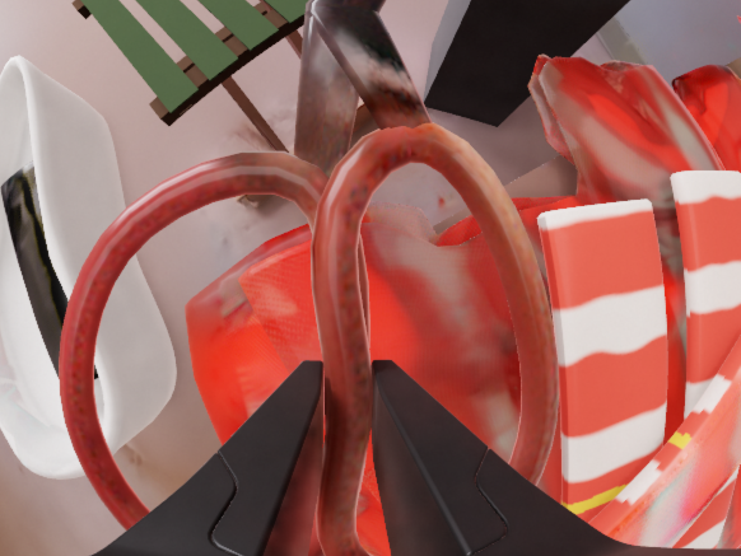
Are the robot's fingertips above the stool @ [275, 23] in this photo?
No.
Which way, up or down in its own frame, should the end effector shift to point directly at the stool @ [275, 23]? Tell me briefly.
It's up.
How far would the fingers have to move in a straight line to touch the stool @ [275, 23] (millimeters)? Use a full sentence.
The straight-line distance between the gripper tips and the stool is 397 millimetres.
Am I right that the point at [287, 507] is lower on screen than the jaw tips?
Yes.
